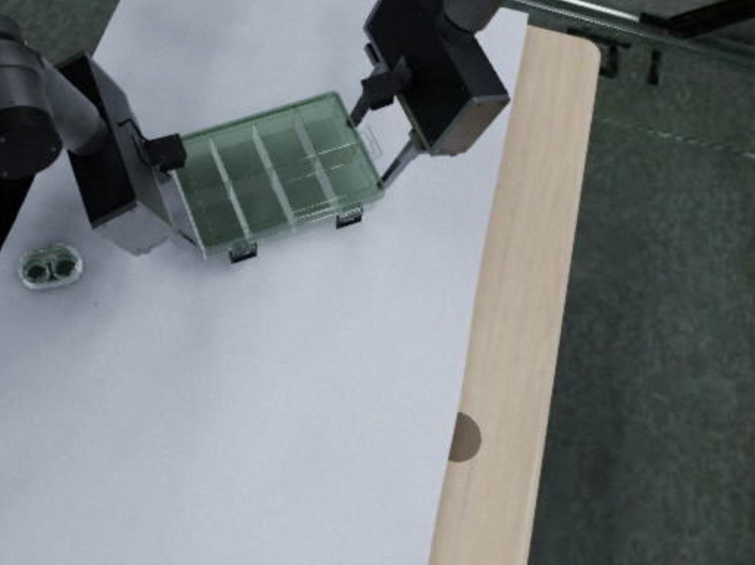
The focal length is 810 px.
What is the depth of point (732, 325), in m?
1.54
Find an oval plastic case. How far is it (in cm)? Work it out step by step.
Position in the image: (68, 263)
Opposite edges: (18, 272), (82, 261)
Size in the image = sqrt((82 - 18)**2 + (272 - 261)**2) = 65 px
Real size ~ 6.4 cm
Distance from the camera = focal length * real size / size in the image = 810 * 6.4 / 65 = 79.8 cm
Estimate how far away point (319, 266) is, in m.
0.86
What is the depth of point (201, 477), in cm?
76.1
